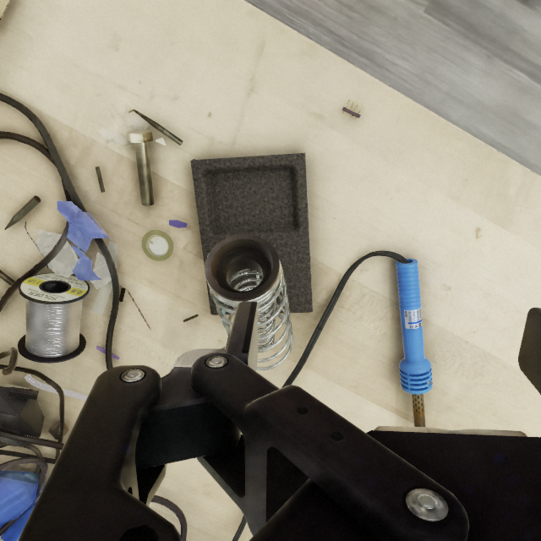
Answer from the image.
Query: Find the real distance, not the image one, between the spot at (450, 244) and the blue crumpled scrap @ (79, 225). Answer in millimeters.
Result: 287 millimeters
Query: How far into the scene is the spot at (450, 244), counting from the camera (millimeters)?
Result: 373 millimeters
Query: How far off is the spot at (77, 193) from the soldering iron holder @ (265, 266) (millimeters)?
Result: 190 millimeters
